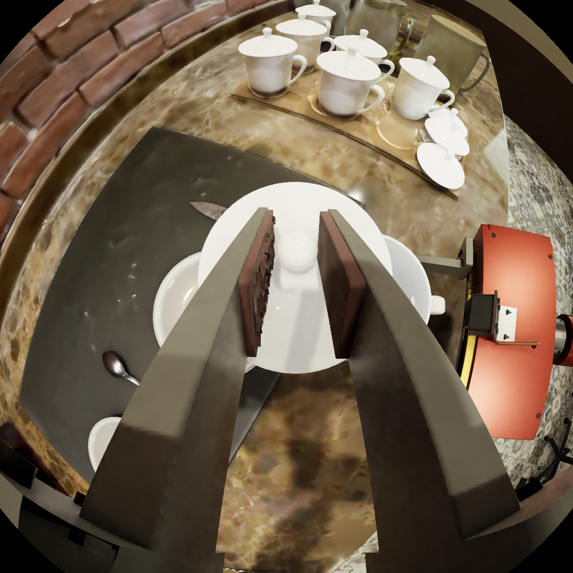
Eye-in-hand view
Depth estimate for the knife located at <214, 212>, please. In inches, please. A rough figure will do. Answer in JSON. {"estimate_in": 12}
the point at <517, 311> further from lens than the point at <242, 443>
Answer in JSON. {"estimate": false}
dist the lid located at <436, 128> to the knife located at <214, 212> in inches? A rough figure will do. Answer in JSON. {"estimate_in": 15}
between the lid located at <436, 128> and the point at <343, 553> which is further from camera
Answer in JSON. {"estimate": "lid located at <436, 128>"}
what's the real distance the point at <296, 492> to the white tea mug located at <342, 98>
In inches, please. A rough figure will do. Answer in JSON. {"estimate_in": 22}
Given the point at <50, 310> and the point at <60, 193>, return the one closer to the camera. Answer in JSON. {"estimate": "point at <50, 310>"}
Camera distance of the white tea mug located at <342, 98> in inches? A rough figure will do. Answer in JSON. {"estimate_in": 12}
Are the camera and the point at <431, 70> separated by more than 4 inches? Answer in JSON. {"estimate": true}
